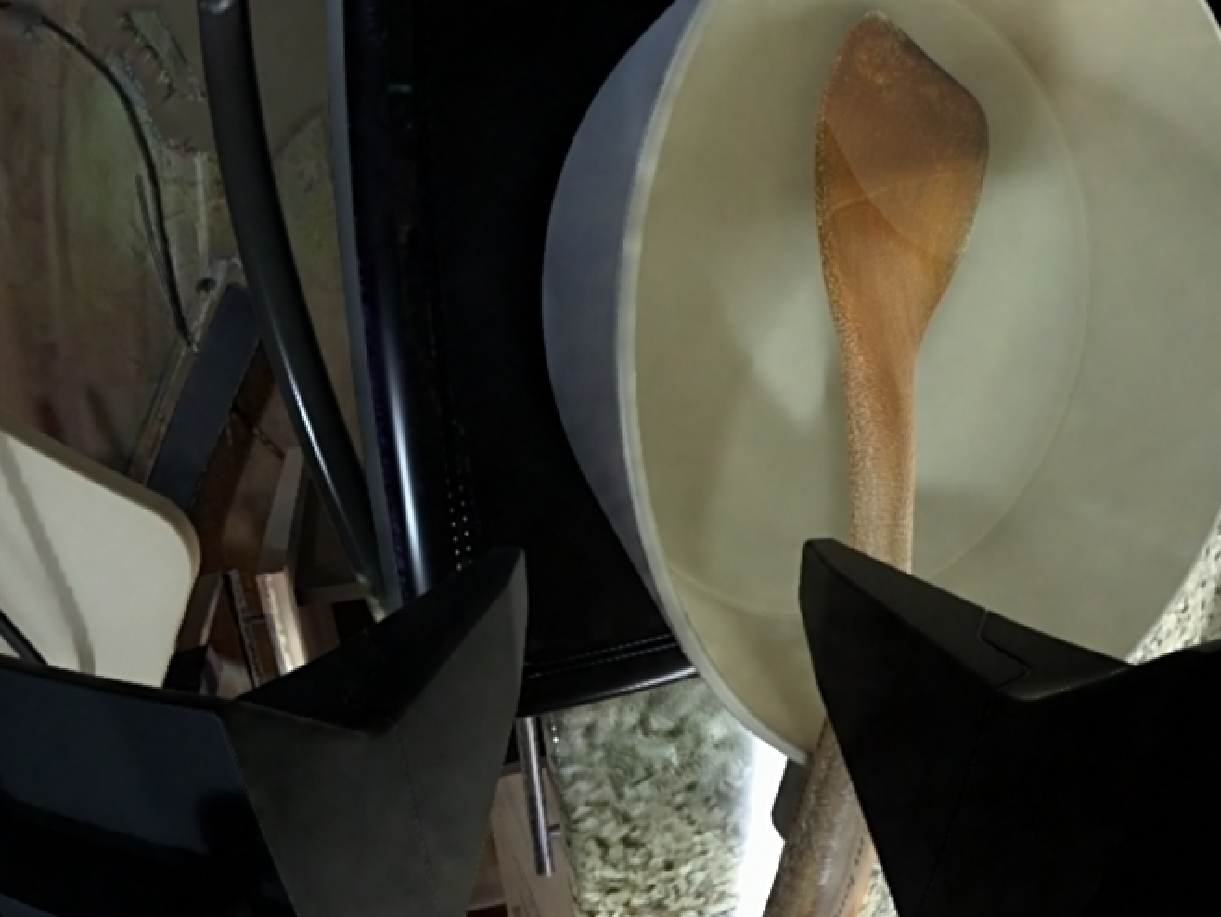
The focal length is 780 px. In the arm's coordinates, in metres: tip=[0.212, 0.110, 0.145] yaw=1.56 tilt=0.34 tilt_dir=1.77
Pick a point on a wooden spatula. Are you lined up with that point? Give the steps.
Wooden spatula: at (893, 277)
Spot straight below the gripper: (486, 390)
Error right in the image ≈ 0.117 m
Error up in the image ≈ 0.035 m
Image right, in the arm's axes = (cos(yaw), sin(yaw)) = (cos(1.56), sin(1.56)) = (0.011, 1.000)
Image up, in the arm's axes = (-sin(yaw), cos(yaw)) = (-1.000, 0.011)
Move = error right × image right + error up × image up = 0.117 × (0.011, 1.000) + 0.035 × (-1.000, 0.011) = (-0.034, 0.117) m
Target = tip + move = (0.212, 0.110) + (-0.034, 0.117) = (0.178, 0.227) m
Length of the move = √((-0.034)² + 0.117²) = 0.122 m
Lined up (within 0.02 m)? 0.122 ≥ 0.02, so no
